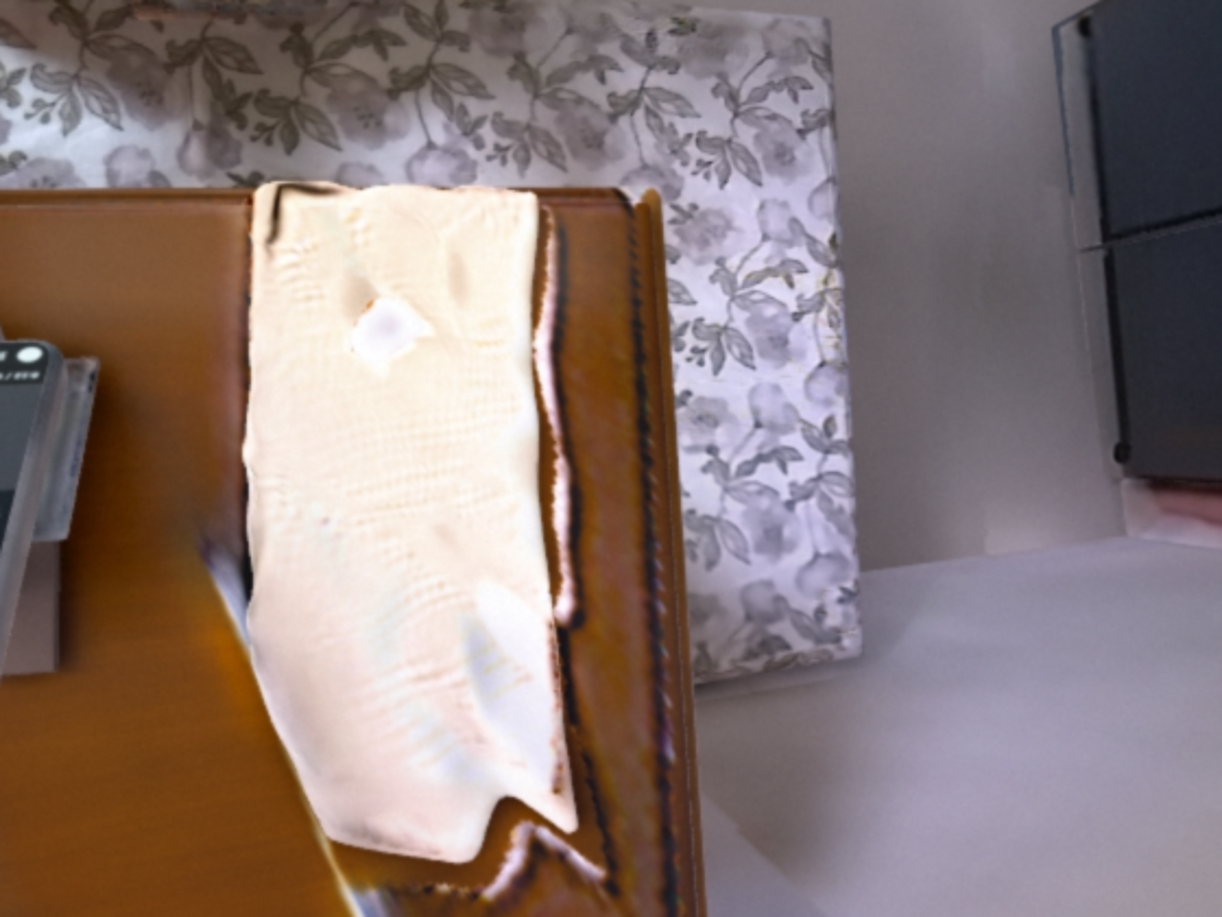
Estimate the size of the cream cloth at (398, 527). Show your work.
Actual size ≈ 25.3 cm
Opposite edges: (377, 186), (420, 857)
Apparent size = √((420 - 377)² + (857 - 186)²) = 672 px
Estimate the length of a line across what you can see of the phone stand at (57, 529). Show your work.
Actual size ≈ 10.9 cm
Opposite edges: (28, 674), (92, 358)
Apparent size = √((92 - 28)² + (674 - 358)²) = 322 px
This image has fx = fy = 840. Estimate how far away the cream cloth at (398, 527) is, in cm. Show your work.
Depth = focal length × actual size / apparent size = 840 × 25.3 / 672 = 31.6 cm
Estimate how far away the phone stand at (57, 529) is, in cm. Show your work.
Depth = focal length × actual size / apparent size = 840 × 10.9 / 322 = 28.4 cm
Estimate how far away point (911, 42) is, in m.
1.529
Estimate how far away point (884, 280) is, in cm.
150.4
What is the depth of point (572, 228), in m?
0.340
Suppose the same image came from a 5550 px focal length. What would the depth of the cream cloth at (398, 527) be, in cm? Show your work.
Depth = focal length × actual size / apparent size = 5550 × 25.3 / 672 = 209.0 cm
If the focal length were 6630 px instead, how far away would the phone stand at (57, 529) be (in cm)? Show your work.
Depth = focal length × actual size / apparent size = 6630 × 10.9 / 322 = 224.4 cm
